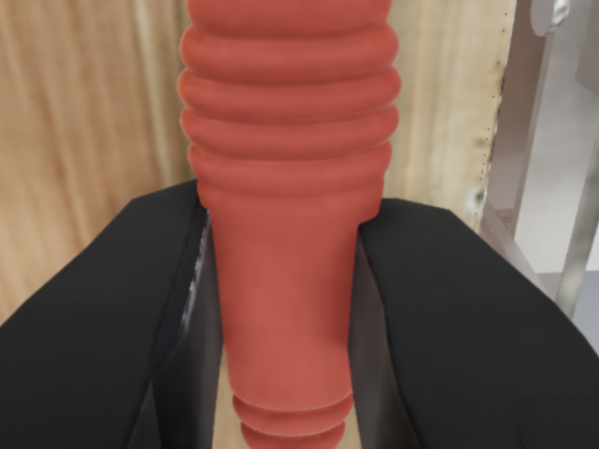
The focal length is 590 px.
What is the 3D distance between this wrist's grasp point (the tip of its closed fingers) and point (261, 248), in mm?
14

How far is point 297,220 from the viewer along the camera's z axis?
65 mm

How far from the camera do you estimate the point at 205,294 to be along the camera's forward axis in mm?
62

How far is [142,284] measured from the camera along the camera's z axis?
0.171 feet

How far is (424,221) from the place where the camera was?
0.068 meters

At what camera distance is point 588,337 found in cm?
81.1

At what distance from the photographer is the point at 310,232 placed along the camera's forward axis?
0.066 metres

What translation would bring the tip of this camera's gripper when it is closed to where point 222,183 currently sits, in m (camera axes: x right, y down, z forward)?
(-0.007, -0.009, -0.019)

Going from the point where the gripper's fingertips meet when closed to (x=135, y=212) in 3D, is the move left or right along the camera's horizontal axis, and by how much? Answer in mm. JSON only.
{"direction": "left", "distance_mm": 17}

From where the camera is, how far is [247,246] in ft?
0.223

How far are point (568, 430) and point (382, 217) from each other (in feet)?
0.110

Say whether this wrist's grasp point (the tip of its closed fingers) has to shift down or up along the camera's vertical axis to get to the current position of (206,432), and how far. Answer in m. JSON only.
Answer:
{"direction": "down", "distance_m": 0.017}

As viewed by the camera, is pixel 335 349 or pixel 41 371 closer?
pixel 41 371

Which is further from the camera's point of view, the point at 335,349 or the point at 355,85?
the point at 335,349

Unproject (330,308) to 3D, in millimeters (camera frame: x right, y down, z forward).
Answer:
(4, 11, 75)

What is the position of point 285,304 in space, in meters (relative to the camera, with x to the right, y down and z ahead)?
(-0.002, 0.010, 0.073)

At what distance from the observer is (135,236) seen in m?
0.061

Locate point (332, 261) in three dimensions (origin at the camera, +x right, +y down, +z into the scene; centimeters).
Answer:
(0.4, 0.4, 7.0)

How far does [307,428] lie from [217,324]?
0.023m

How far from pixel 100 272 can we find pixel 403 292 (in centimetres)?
2.8

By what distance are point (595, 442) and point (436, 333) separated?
1.3cm

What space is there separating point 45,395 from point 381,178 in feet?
0.135

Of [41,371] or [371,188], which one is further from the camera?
[371,188]

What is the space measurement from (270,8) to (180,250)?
25mm

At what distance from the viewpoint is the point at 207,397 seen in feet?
0.208
